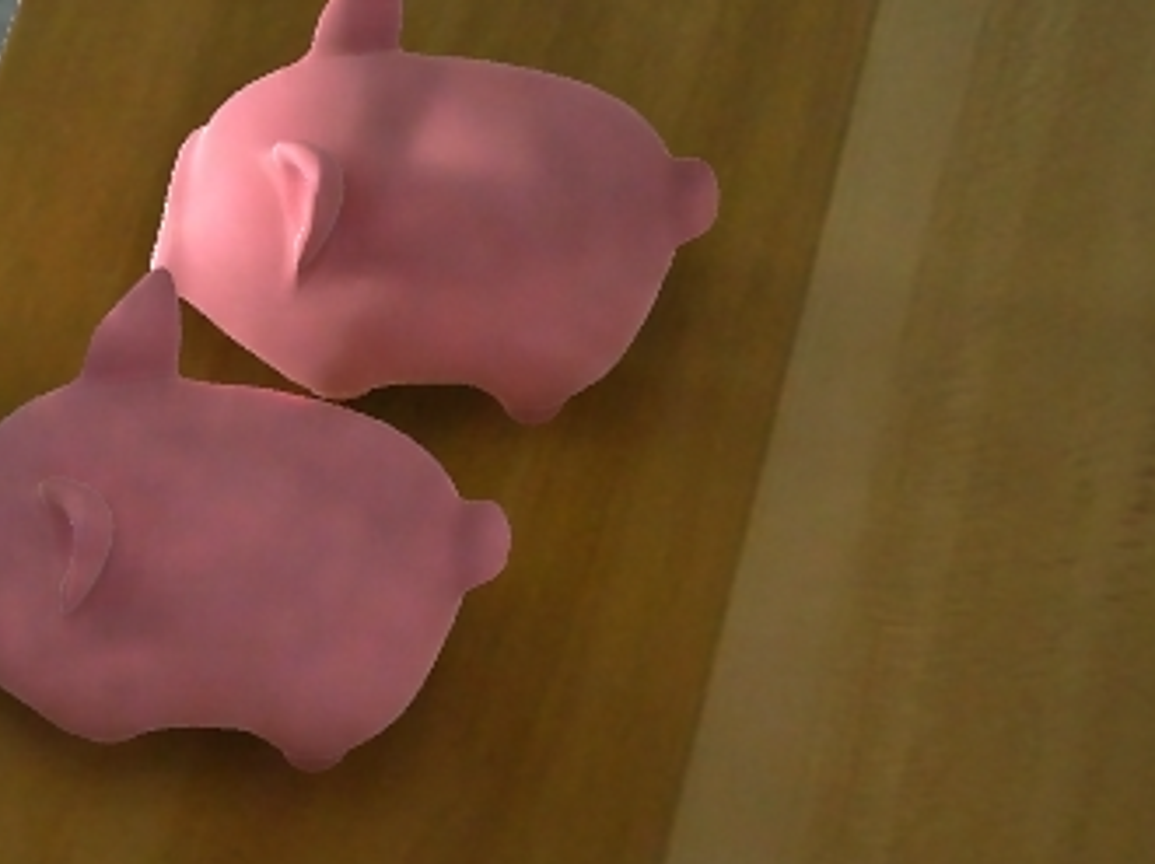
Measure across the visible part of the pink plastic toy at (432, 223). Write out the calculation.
Physical size ≈ 4.1 cm
Opposite edges: (238, 92), (623, 353)
Apparent size = √((623 − 238)² + (353 − 92)²) = 465 px
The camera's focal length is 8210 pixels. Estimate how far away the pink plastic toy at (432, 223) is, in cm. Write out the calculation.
Depth = focal length × physical size / apparent size = 8210 × 4.1 / 465 = 72.4 cm
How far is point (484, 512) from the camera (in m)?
0.691
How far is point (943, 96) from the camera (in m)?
0.773
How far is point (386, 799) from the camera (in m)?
0.699
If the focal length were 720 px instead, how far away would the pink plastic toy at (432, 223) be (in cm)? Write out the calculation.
Depth = focal length × physical size / apparent size = 720 × 4.1 / 465 = 6.3 cm
